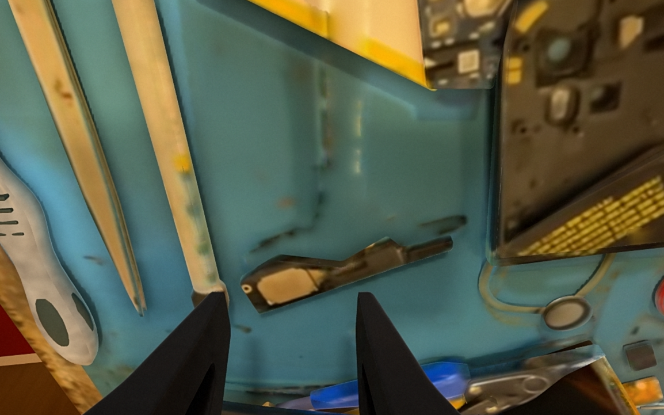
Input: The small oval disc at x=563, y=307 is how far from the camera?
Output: 5.8 in.
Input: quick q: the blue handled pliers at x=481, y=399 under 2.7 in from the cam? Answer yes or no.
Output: No.
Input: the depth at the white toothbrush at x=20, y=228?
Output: 4.7 in.
